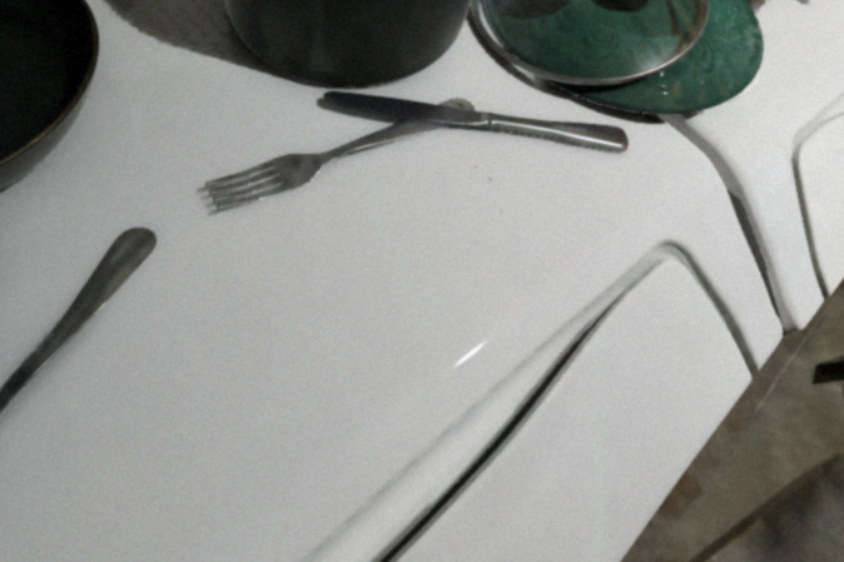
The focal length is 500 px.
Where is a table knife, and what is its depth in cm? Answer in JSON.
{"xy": [602, 140], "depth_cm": 36.6}
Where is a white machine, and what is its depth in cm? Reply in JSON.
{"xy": [531, 496], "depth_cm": 27.8}
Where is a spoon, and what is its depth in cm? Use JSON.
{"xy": [135, 239], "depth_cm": 26.6}
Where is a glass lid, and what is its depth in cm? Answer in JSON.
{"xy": [584, 10], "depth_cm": 38.3}
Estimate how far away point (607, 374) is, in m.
0.314
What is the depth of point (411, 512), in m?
0.257
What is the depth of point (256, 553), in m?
0.211
